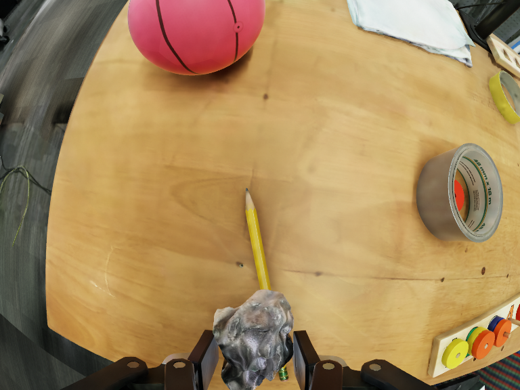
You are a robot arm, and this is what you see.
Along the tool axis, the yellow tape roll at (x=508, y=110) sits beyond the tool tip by 5.5 centimeters.
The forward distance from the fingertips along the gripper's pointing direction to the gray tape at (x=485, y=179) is 3.7 centimeters.
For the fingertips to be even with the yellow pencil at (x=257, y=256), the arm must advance 6.3 centimeters.
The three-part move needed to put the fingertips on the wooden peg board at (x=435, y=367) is 19.6 centimeters right, 9.8 centimeters down and 5.6 centimeters forward.
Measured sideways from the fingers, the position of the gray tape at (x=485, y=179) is 23.4 centimeters right.
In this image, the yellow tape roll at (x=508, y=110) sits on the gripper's right.
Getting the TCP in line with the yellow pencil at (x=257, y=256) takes 0.1 centimeters right and 4.5 centimeters up.
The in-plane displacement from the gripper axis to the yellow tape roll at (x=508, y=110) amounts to 36.3 centimeters right and 21.7 centimeters up.
